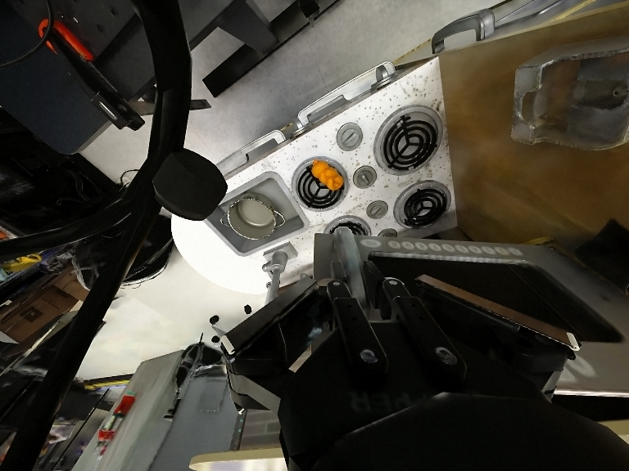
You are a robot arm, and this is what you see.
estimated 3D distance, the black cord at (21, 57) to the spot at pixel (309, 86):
799 mm
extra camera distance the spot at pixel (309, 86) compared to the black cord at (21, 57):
614 mm
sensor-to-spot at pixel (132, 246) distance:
55 mm
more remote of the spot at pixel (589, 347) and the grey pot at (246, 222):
the grey pot at (246, 222)
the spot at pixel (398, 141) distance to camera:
398 mm
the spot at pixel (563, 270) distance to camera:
222 mm
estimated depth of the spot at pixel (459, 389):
61 mm
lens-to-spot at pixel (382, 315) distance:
127 mm
